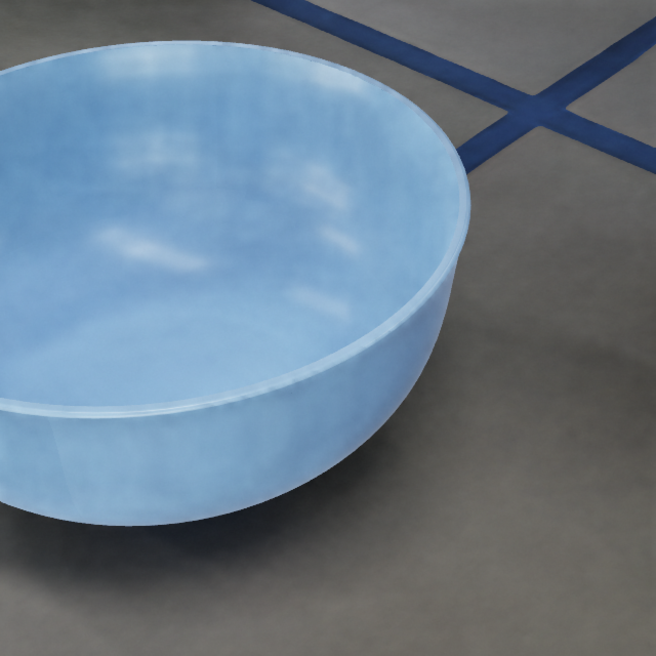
Can you tell how far the point at (514, 68) is from the camera?
(1) 0.392 m
(2) 0.586 m

2

I need to know which of the point at (199, 242) and the point at (303, 623) is farther from the camera.
(1) the point at (303, 623)
(2) the point at (199, 242)

2

What distance separates the point at (16, 292) from the camera?
(1) 0.972 m
(2) 0.689 m
(3) 0.488 m
(4) 1.373 m

3

Please report the distance between the lens and the point at (118, 211).
(1) 0.500 m
(2) 0.281 m

1

